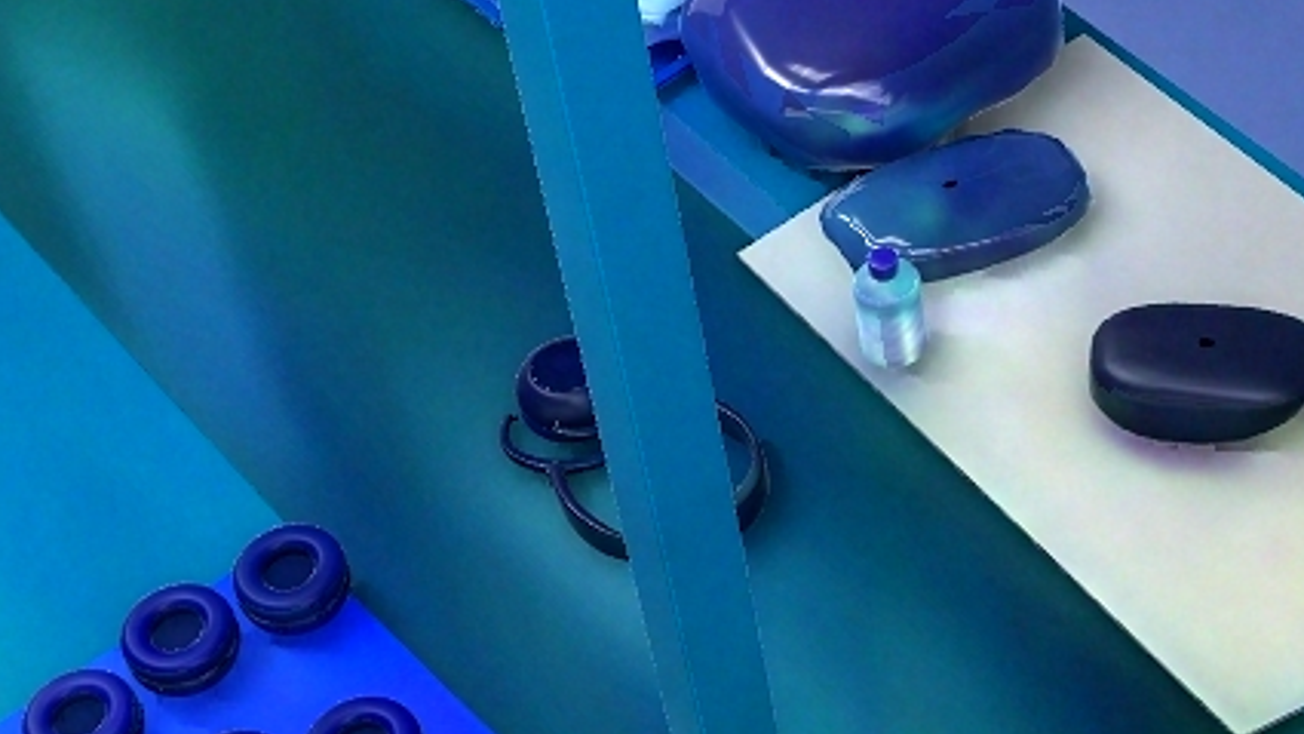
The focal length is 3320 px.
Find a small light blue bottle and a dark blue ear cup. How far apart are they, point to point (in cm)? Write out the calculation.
Small light blue bottle: pixel (888, 296), depth ≈ 231.2 cm
Dark blue ear cup: pixel (173, 618), depth ≈ 228.2 cm
Offset in the image plane ≈ 54.2 cm
Depth offset = 231.2 − 228.2 = 3.0 cm
Straight-line distance = √(offset in the image plane² + depth offset²) = √(54.2² + 3.0²) = 54.3 cm
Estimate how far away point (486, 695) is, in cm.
225.4
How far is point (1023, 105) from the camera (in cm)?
251.0
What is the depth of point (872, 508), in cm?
230.4
